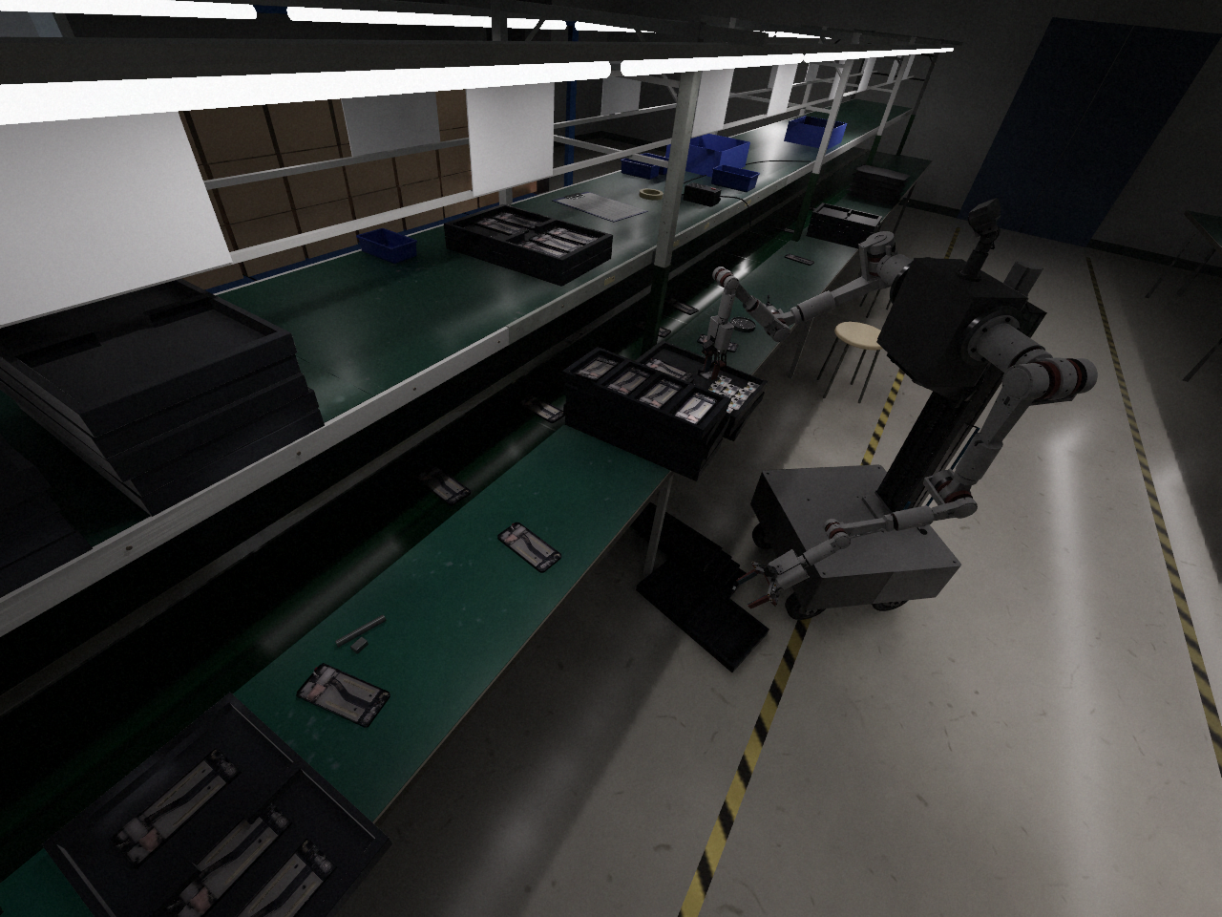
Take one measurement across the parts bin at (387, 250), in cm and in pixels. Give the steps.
True size ≈ 17.2 cm
Edge pixels: (358, 235), (416, 255)
Size in the image = sqrt((416 - 358)^2 + (255 - 235)^2) = 61 px
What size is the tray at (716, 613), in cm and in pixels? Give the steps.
True size ≈ 49.0 cm
Edge pixels: (655, 569), (751, 651)
Size in the image = sqrt((751 - 655)^2 + (651 - 569)^2) = 126 px
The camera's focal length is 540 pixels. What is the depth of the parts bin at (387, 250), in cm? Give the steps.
Distance = focal length * true size / size in the image = 540 * 17.2 / 61 = 152.3 cm
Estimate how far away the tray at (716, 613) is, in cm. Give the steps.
Distance = focal length * true size / size in the image = 540 * 49.0 / 126 = 210.0 cm
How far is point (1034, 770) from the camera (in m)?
1.823
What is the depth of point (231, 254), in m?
0.859
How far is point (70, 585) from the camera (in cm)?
74.4
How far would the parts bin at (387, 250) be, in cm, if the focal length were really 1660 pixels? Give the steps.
Distance = focal length * true size / size in the image = 1660 * 17.2 / 61 = 468.1 cm
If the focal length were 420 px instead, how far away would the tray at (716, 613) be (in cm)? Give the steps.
Distance = focal length * true size / size in the image = 420 * 49.0 / 126 = 163.3 cm
